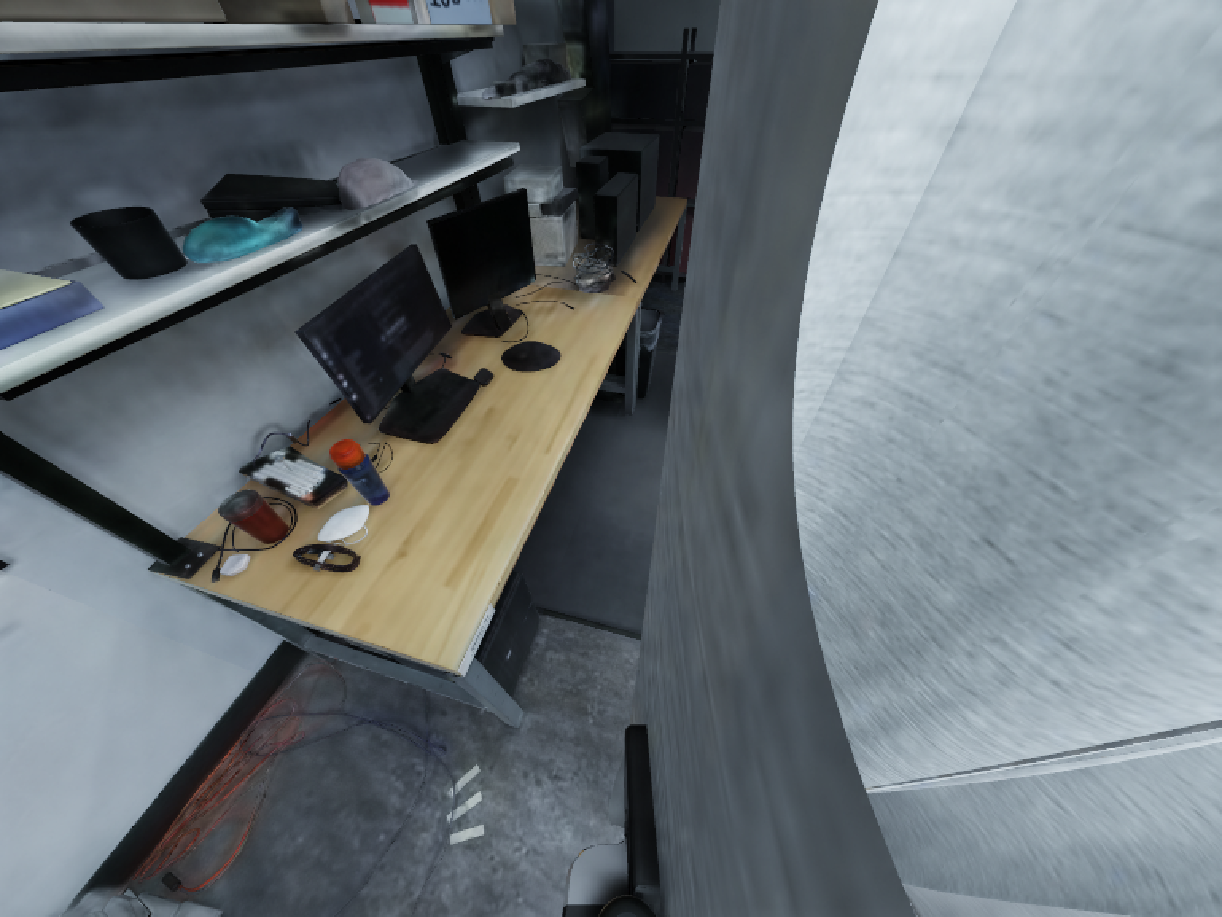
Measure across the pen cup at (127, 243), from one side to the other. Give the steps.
Actual span ≈ 12.5 cm
Edge pixels: (108, 263), (156, 214)
Apparent span = √((156 − 108)² + (263 − 214)²) = 69 px
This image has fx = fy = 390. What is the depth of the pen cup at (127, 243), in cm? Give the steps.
Depth = focal length × actual span ÷ apparent span = 390 × 12.5 ÷ 69 = 70.7 cm
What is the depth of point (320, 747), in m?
1.371
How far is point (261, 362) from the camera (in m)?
1.219
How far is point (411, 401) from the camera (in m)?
1.464
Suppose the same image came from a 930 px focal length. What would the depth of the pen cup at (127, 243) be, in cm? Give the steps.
Depth = focal length × actual span ÷ apparent span = 930 × 12.5 ÷ 69 = 168.5 cm
